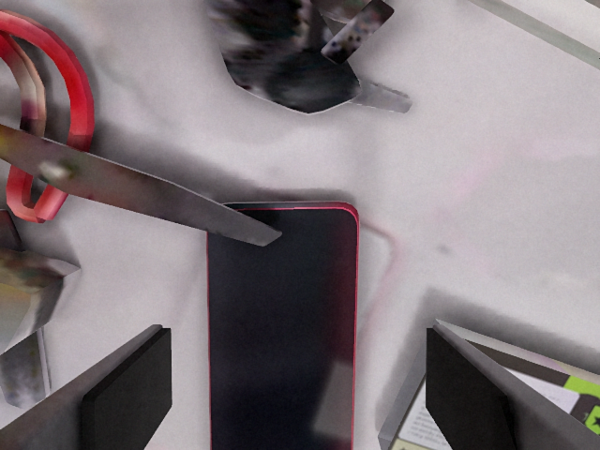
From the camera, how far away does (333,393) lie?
0.215 m

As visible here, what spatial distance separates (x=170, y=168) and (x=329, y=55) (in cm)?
9.7

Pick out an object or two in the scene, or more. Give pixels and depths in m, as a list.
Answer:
- scissors (54, 168): 0.180 m

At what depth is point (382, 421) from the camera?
0.756 feet

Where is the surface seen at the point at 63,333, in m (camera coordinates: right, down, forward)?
(-0.132, 0.060, 0.220)

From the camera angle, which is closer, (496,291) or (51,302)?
(51,302)

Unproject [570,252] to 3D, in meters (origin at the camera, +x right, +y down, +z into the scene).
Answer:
(0.145, 0.015, 0.213)

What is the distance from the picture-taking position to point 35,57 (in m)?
0.195

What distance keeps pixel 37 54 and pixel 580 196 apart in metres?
0.284

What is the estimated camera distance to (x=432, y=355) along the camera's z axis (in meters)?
0.131

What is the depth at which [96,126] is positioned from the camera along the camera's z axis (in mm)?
200

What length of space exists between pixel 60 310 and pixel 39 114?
0.338 feet

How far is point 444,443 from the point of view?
0.692 feet

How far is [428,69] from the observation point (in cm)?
19.6

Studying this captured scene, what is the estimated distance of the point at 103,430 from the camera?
0.091 meters

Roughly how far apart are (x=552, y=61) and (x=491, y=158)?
5.4 centimetres

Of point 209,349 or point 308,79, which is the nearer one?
point 308,79
